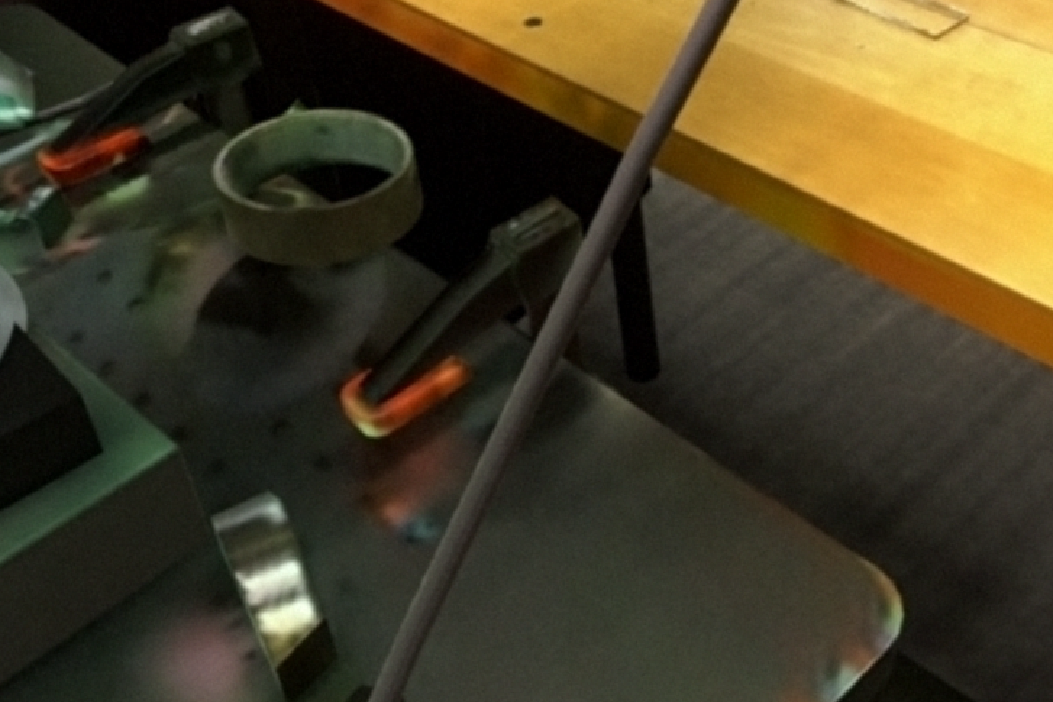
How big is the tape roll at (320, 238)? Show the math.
Real size ≈ 8.0 cm
Edge pixels: (220, 206), (414, 157)
Size in pixels = √((414 − 220)² + (206 − 157)²) = 200 px
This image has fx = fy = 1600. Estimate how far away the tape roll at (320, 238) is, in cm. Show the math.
Depth = focal length × real size / size in pixels = 1600 × 8.0 / 200 = 64.0 cm
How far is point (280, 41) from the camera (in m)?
1.272
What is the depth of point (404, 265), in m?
0.642
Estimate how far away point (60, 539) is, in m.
0.483
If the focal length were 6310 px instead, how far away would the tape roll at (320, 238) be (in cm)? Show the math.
Depth = focal length × real size / size in pixels = 6310 × 8.0 / 200 = 252.4 cm
